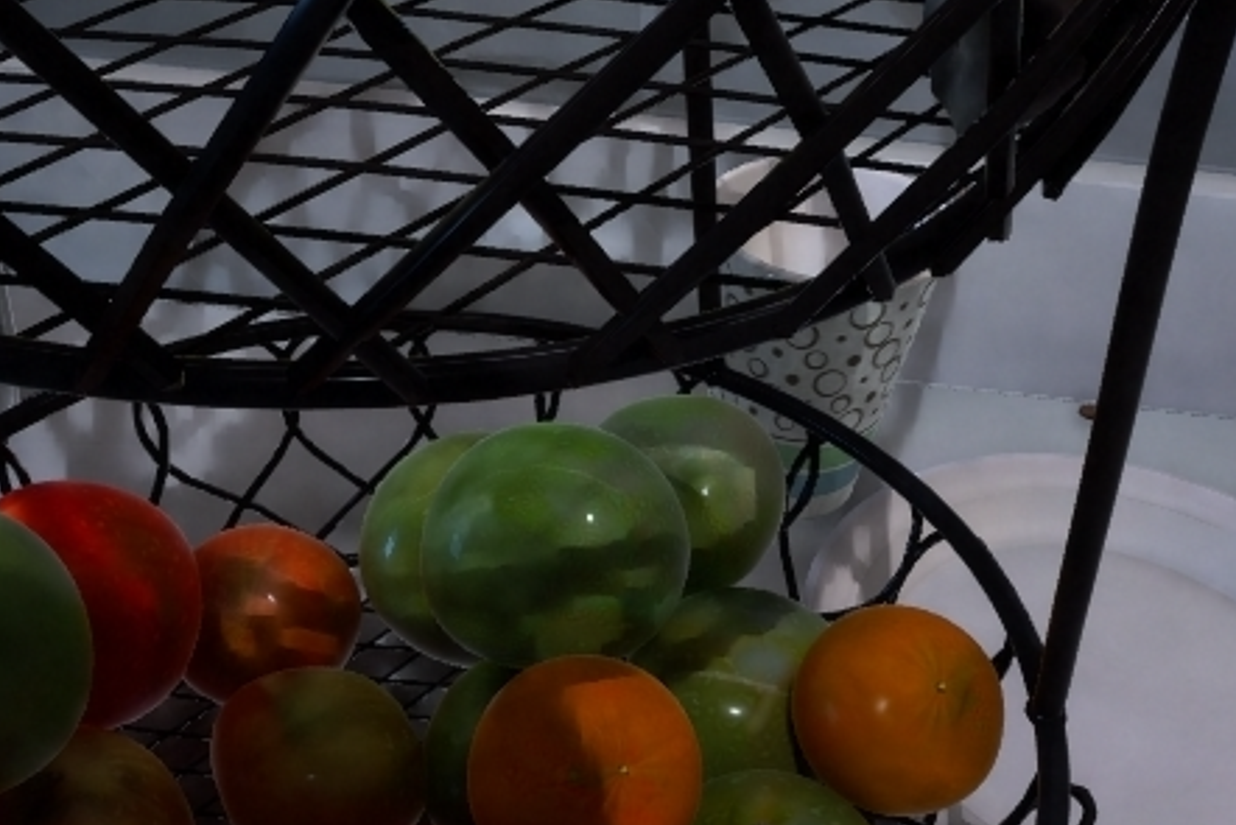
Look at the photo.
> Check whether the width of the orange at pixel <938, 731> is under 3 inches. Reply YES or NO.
YES.
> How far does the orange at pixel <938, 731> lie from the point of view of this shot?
About 12.6 inches.
